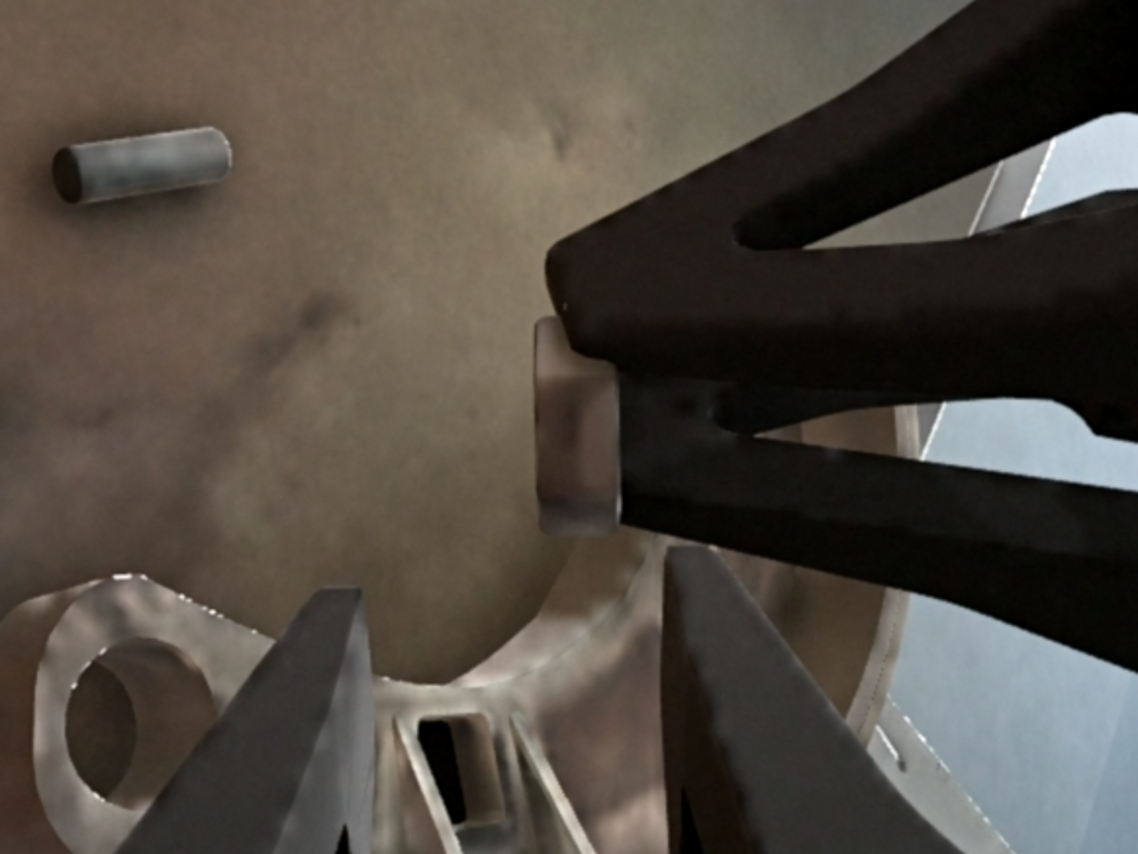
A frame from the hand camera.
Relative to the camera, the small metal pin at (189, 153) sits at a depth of 296 millimeters.
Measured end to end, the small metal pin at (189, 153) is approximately 32 millimeters.
